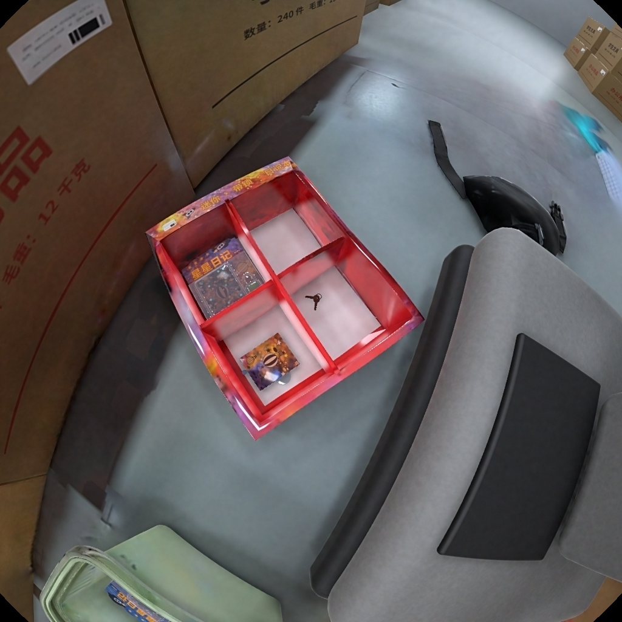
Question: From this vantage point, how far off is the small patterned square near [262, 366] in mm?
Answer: 381 millimeters.

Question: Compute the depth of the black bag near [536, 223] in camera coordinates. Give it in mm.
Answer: 406 millimeters.

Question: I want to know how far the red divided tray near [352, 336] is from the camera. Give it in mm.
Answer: 405 millimeters.

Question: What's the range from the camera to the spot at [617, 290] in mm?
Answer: 477 millimeters.

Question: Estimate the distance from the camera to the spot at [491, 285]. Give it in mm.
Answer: 238 millimeters.

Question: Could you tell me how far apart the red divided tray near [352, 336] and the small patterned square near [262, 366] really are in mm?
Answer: 132 millimeters.

